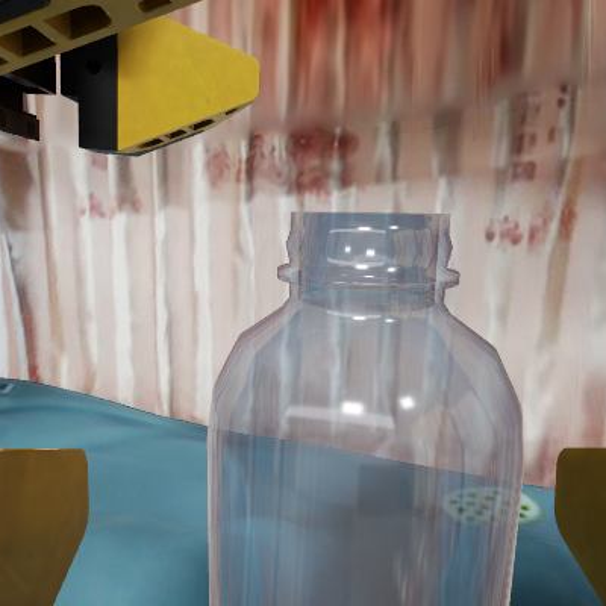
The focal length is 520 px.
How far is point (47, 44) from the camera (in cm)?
10.7
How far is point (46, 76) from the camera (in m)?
0.200
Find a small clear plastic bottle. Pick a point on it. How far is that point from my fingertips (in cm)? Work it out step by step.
Where the fingertips would meet: pixel (318, 482), depth ≈ 9.1 cm
Small clear plastic bottle: pixel (359, 384), depth ≈ 6.7 cm
Forward = object depth − fingertip depth = 6.7 − 9.1 = -2.4 cm
Right of the fingertips ≈ 0.3 cm
Down from the fingertips ≈ -2.1 cm
Total distance = √(forward² + right² + down²) = √((-2.4)² + 0.3² + (-2.1)²) = 3.2 cm
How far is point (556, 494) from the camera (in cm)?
9.1
